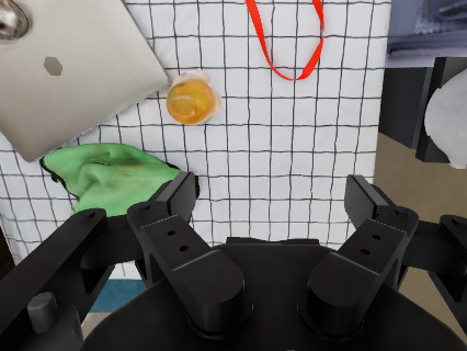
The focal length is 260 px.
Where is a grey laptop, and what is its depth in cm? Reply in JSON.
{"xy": [61, 91], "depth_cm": 42.1}
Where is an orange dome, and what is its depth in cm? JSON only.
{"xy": [189, 102], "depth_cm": 38.4}
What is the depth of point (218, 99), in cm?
43.7
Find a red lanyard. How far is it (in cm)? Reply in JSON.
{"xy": [252, 10], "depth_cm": 39.6}
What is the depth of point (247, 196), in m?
0.491
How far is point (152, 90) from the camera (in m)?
0.420
